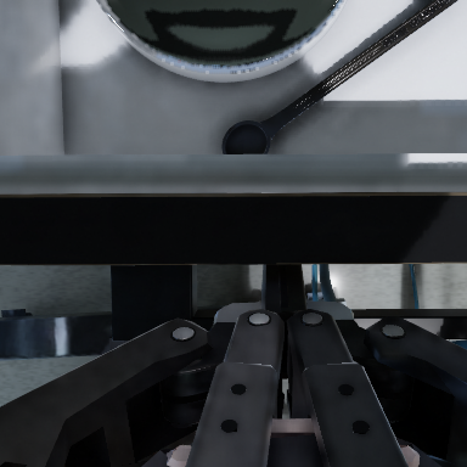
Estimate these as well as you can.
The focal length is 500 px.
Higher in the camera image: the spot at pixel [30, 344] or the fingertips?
The fingertips.
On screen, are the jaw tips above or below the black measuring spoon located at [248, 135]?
Below.
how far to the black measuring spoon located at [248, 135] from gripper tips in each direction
Left 1.4 centimeters; up 2.8 centimeters; forward 9.5 centimeters.
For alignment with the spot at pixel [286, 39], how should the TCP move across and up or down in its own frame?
Right 0.4 centimeters; up 7.2 centimeters.
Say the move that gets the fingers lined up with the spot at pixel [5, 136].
Left 10.5 centimeters; up 3.8 centimeters.
